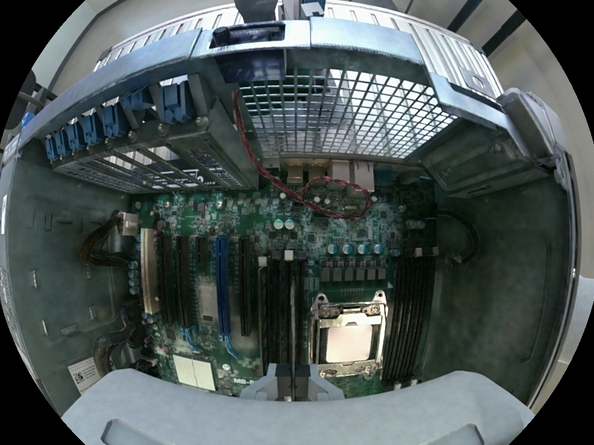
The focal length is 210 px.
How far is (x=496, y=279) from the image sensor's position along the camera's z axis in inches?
4.06

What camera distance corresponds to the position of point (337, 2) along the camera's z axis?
0.24 metres

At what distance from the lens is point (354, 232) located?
185mm

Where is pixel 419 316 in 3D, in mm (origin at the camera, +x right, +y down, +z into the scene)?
(125, 96, 175)

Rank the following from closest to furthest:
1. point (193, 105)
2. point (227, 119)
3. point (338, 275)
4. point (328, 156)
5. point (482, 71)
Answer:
1. point (193, 105)
2. point (227, 119)
3. point (328, 156)
4. point (338, 275)
5. point (482, 71)

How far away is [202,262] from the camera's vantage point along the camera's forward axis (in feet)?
0.56

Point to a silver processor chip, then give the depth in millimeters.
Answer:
[357,345], 171 millimeters

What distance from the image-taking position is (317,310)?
0.18 m

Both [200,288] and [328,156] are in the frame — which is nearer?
[328,156]

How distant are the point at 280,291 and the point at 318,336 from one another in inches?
2.16

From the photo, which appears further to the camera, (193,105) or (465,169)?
(465,169)

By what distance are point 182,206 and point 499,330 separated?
0.960 feet

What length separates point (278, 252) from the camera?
168 millimetres

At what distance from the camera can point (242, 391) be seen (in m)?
0.08

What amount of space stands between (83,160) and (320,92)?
8.85 inches

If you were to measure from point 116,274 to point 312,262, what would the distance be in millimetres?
208

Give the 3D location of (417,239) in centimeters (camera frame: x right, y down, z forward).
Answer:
(11.8, 1.7, 18.4)

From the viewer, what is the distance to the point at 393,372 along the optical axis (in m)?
0.17
